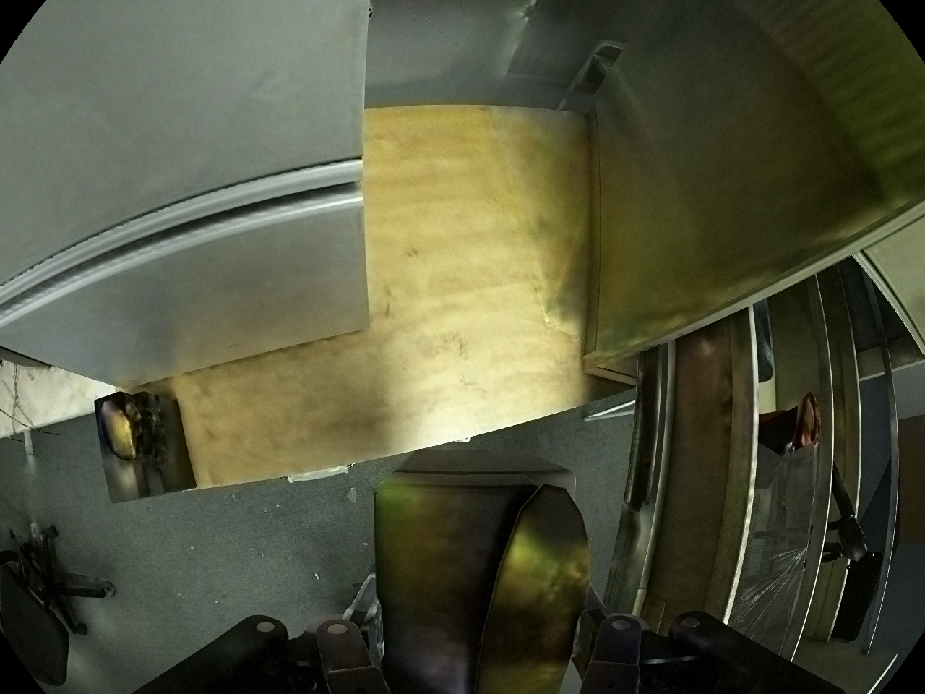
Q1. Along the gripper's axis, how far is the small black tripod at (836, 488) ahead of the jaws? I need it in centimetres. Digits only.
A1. 11.7

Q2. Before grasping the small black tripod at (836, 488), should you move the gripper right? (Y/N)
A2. Y

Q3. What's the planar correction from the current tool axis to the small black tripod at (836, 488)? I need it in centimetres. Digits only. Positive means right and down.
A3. (39.2, 4.0)

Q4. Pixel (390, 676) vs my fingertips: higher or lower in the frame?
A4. lower

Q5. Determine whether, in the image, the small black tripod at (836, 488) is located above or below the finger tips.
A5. above

